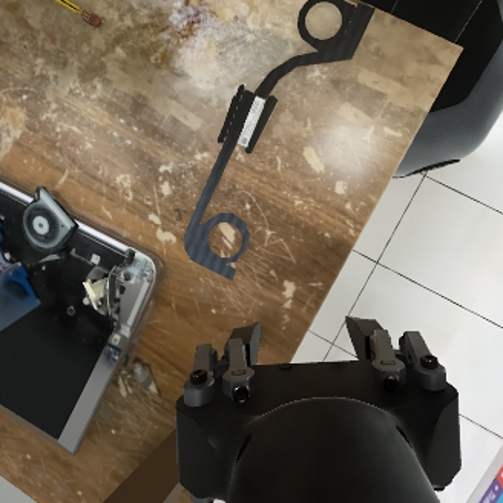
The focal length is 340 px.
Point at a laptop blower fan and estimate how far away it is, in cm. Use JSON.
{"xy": [43, 213], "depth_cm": 32.4}
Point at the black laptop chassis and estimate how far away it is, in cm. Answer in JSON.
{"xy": [75, 339], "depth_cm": 33.7}
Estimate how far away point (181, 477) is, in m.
0.105
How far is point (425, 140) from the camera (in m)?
0.753
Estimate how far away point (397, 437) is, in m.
0.079
